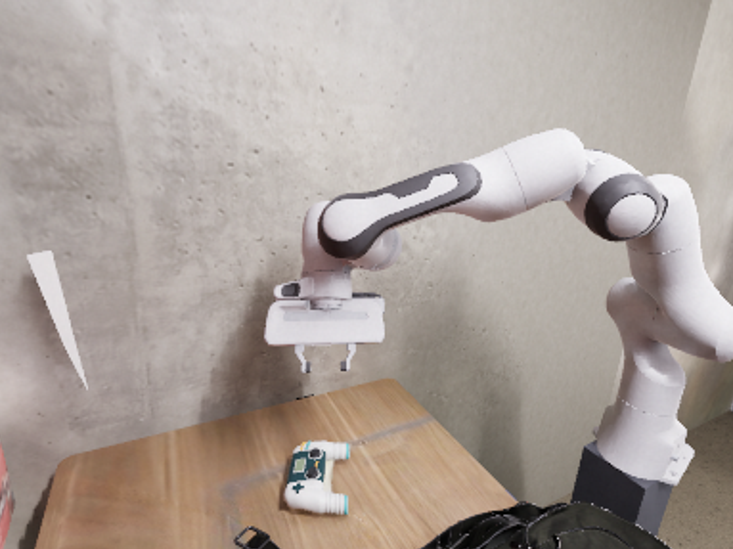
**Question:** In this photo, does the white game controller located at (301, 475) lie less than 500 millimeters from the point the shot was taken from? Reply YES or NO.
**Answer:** NO

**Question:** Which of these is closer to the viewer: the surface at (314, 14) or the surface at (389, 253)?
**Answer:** the surface at (389, 253)

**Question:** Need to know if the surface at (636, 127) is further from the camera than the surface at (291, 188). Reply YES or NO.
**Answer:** YES

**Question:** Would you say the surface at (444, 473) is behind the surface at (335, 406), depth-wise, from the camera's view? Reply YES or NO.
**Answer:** NO

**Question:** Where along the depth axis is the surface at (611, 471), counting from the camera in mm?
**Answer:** around 826 millimeters

